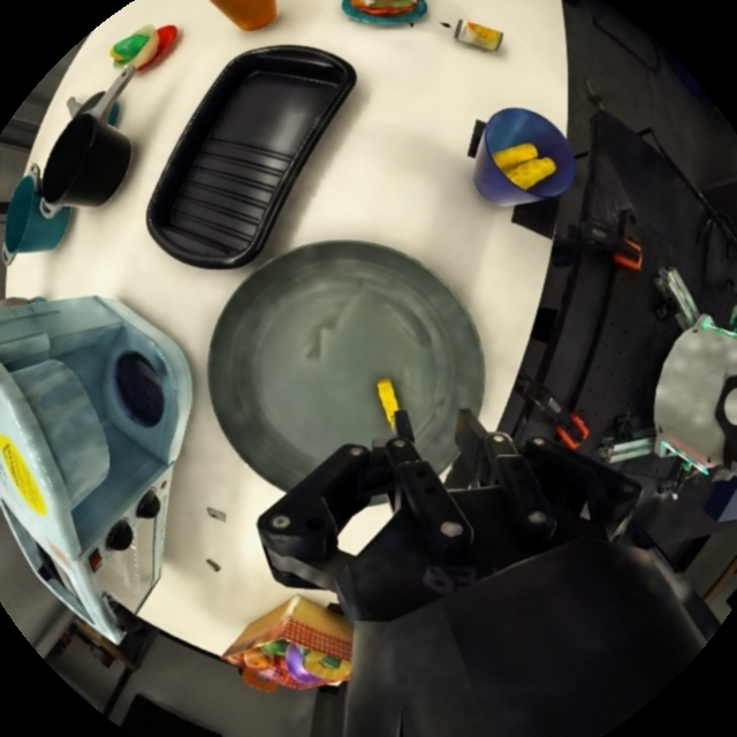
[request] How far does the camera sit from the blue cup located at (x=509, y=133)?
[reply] About 18.0 cm from the camera.
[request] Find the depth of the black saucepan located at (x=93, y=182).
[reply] The depth is 18.7 cm.
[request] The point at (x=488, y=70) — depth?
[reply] Its depth is about 19.4 cm.
